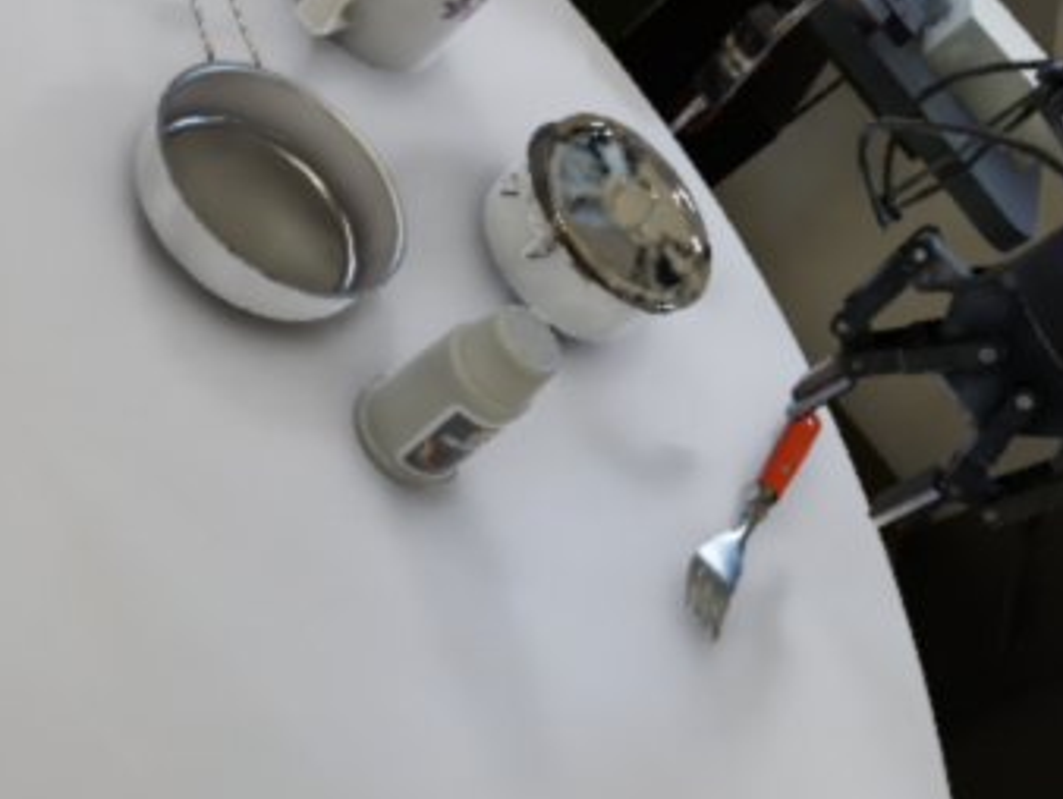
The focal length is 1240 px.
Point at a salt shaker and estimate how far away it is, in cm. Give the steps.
Pixel: (511, 357)
Opposite edges: (371, 464), (540, 316)
Apparent size = sqrt((540 - 371)**2 + (464 - 316)**2) = 225 px
Actual size ~ 7.9 cm
Distance = focal length * actual size / apparent size = 1240 * 7.9 / 225 = 43.5 cm
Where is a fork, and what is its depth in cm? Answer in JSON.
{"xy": [709, 558], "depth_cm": 54.4}
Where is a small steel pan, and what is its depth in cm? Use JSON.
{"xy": [205, 174], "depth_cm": 44.2}
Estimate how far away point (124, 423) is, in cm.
37.0
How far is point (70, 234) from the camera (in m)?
0.389
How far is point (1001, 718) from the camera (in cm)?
152.3
